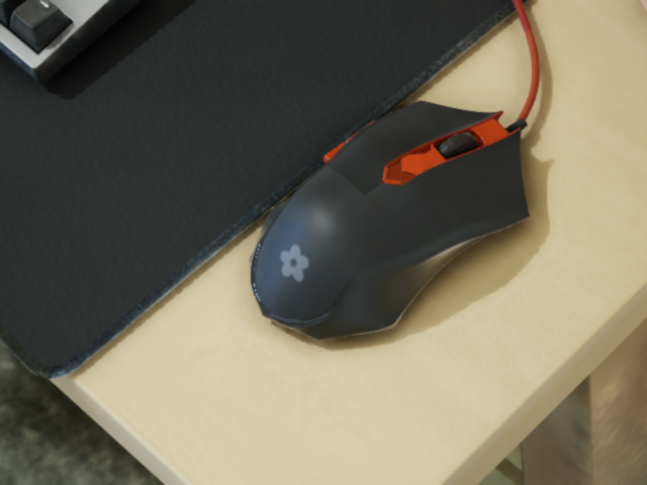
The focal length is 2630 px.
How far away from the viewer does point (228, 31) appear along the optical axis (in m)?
1.086

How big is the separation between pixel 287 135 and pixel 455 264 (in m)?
0.089

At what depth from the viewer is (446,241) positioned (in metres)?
1.004

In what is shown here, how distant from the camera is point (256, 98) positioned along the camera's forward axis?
3.507ft

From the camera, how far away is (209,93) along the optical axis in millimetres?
1072

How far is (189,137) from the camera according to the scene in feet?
3.488

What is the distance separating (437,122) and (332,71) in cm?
6.0

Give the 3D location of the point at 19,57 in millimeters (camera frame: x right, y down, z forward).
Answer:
(-123, -75, 1070)

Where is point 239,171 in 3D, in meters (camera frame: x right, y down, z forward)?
(-0.034, -0.029, 1.053)

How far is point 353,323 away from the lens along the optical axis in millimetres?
1006

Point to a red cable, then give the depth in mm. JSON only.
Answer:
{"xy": [535, 68], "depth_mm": 1059}

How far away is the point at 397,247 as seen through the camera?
3.277 ft

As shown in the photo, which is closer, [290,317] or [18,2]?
[290,317]

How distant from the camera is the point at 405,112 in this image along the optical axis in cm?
104.0

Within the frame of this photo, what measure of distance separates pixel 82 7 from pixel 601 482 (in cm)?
30.8

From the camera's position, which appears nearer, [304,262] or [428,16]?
[304,262]

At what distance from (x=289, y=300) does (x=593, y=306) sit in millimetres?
117
